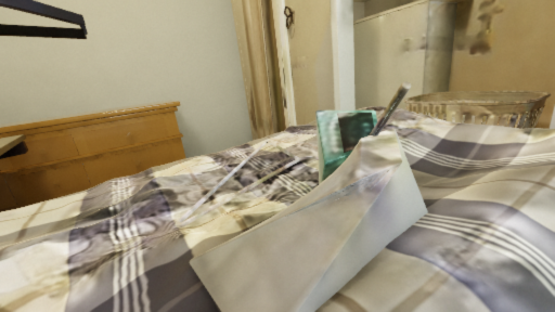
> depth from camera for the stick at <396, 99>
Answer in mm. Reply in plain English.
It's roughly 269 millimetres from the lens.
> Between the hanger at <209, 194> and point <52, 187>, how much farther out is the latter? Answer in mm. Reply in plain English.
Point <52, 187> is farther by 1165 millimetres.
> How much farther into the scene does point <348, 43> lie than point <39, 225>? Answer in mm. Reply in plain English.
My estimate is 1001 millimetres.
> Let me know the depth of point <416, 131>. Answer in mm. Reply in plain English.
Approximately 639 millimetres.
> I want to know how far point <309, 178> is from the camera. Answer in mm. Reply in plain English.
Point <309, 178> sits about 530 millimetres away.
